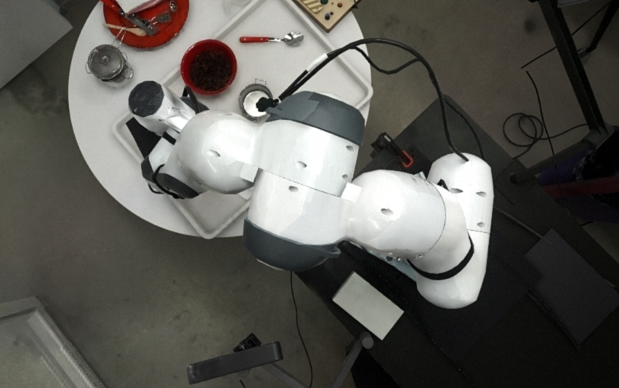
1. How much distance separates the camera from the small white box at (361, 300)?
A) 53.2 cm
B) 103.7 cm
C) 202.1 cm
B
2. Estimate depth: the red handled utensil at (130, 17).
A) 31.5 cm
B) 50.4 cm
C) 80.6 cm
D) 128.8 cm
D
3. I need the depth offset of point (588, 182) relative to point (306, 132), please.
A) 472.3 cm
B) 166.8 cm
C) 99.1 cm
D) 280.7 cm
C
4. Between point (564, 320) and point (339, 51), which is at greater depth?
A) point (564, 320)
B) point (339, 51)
A
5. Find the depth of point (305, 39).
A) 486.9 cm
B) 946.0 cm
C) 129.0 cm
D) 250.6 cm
C
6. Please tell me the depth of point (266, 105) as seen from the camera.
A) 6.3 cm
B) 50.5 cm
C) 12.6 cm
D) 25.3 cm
B
